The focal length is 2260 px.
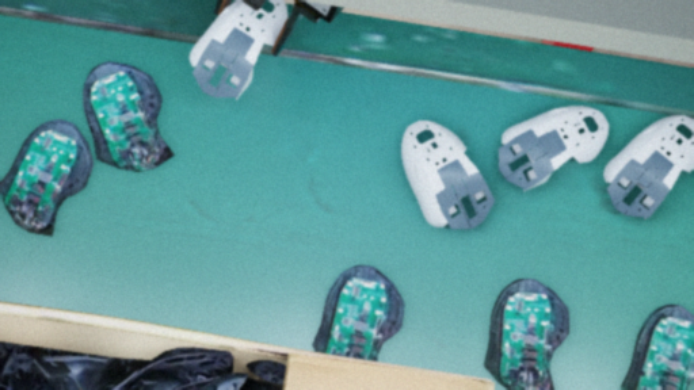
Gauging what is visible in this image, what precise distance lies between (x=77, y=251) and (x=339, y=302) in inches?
10.07

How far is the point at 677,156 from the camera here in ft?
7.127

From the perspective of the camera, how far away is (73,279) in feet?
7.087

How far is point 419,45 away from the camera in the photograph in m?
2.213

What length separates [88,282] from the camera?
216.0 centimetres

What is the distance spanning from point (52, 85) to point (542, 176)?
1.588 ft

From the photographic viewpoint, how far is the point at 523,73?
221.1 cm

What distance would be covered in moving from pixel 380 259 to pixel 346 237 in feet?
0.127

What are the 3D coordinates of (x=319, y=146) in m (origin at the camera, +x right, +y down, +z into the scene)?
(-0.027, -0.047, 2.196)

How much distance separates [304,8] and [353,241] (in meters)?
0.260

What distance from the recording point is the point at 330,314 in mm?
2160

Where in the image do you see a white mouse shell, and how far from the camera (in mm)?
(250, 45), 2089 mm

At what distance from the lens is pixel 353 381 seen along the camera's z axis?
1.980m

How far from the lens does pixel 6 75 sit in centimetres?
219.9

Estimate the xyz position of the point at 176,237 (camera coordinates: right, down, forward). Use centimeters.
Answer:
(-16.4, 4.1, 217.2)
